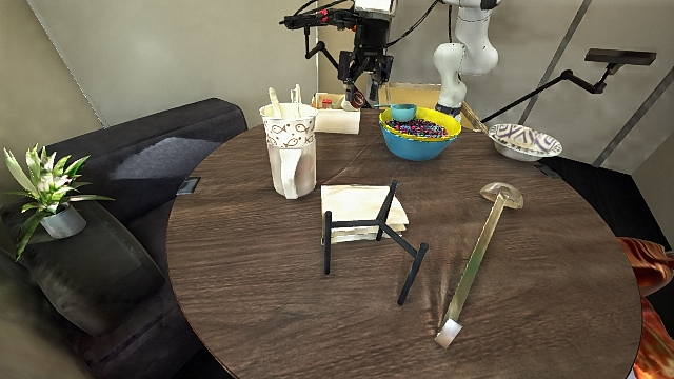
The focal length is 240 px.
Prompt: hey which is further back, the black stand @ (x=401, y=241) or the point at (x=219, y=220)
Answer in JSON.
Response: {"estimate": "point at (x=219, y=220)"}

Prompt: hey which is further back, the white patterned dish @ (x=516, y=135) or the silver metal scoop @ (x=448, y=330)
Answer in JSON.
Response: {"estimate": "white patterned dish"}

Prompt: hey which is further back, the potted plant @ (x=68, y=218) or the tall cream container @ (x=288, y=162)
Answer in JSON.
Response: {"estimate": "potted plant"}

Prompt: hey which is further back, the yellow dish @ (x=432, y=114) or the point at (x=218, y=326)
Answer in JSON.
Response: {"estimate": "yellow dish @ (x=432, y=114)"}

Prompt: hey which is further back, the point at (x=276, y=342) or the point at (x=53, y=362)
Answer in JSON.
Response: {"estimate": "point at (x=53, y=362)"}

